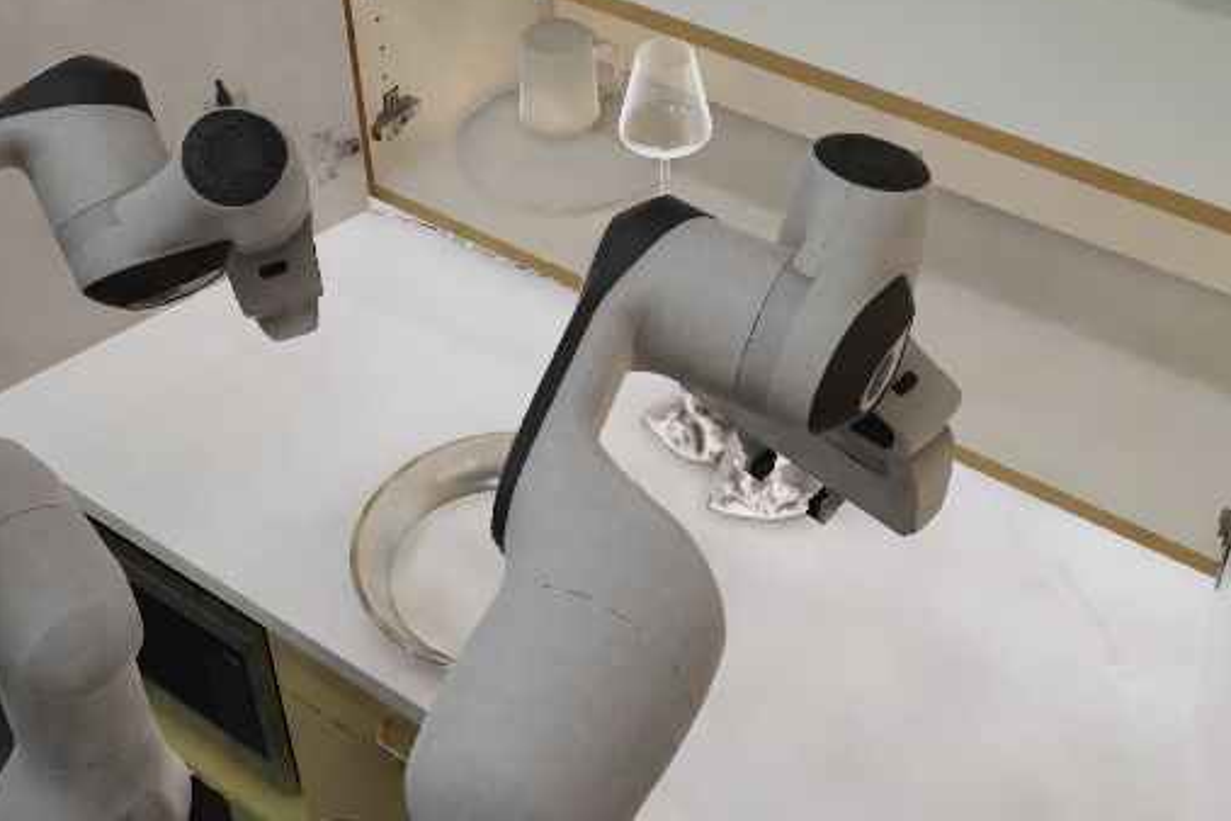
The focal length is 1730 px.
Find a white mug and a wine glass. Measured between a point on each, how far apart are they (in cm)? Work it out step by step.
White mug: pixel (554, 95), depth ~ 169.8 cm
Wine glass: pixel (676, 129), depth ~ 148.2 cm
Offset across the image ~ 11.6 cm
Depth offset = 169.8 - 148.2 = 21.6 cm
Straight-line distance = sqrt(offset across the image**2 + depth offset**2) = sqrt(11.6**2 + 21.6**2) = 24.5 cm
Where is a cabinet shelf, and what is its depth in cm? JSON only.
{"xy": [979, 25], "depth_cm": 132.7}
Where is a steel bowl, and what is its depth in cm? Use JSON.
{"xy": [404, 511], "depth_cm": 179.0}
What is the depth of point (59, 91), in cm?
118.5
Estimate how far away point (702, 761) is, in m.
1.582
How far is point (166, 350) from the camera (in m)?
2.040
